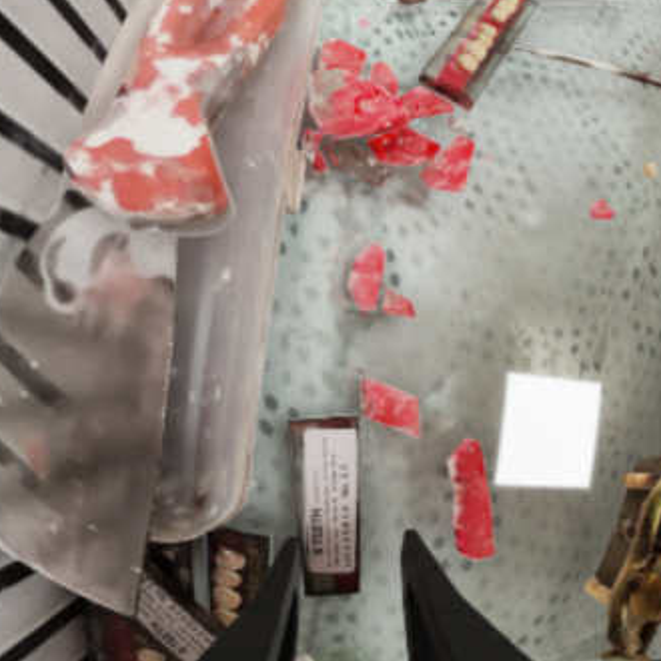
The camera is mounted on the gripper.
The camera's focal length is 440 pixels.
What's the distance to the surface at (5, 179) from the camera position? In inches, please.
3.9
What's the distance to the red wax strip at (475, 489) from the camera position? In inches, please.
5.3
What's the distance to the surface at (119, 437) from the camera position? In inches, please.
3.3
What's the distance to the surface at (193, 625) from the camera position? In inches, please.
4.6
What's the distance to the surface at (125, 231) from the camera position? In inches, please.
3.5
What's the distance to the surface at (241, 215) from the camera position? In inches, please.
4.0
